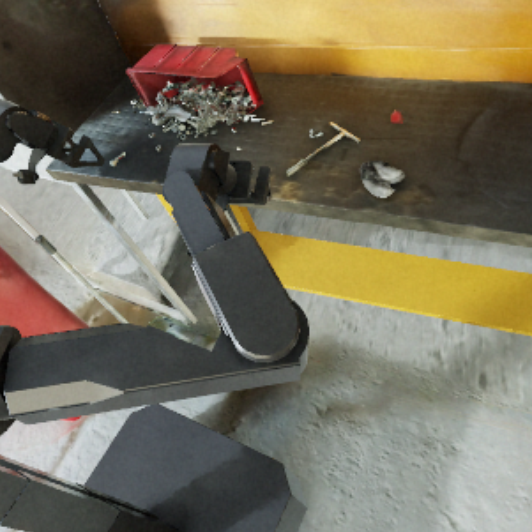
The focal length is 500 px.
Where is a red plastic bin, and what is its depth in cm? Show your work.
Pixel: (216, 60)
Endpoints: (127, 72), (255, 81)
Size in the image = sqrt((255 - 127)^2 + (81 - 72)^2) = 128 px
True size: about 32.1 cm
Distance from the camera = focal length * true size / size in the image = 500 * 32.1 / 128 = 125.4 cm
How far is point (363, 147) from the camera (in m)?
1.076
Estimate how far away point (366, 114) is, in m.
1.144
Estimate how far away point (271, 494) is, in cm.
138.4
